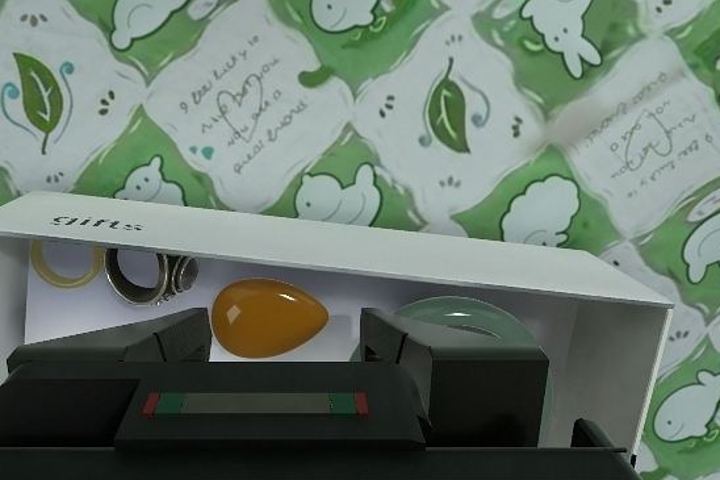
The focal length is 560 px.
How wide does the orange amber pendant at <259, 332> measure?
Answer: The span of the orange amber pendant at <259, 332> from edge to edge is 2.6 centimetres.
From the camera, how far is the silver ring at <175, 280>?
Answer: The camera's distance to the silver ring at <175, 280> comes out to 17.1 centimetres.
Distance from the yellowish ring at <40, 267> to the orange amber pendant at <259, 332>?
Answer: The vector from the orange amber pendant at <259, 332> to the yellowish ring at <40, 267> has a length of 7.3 centimetres.
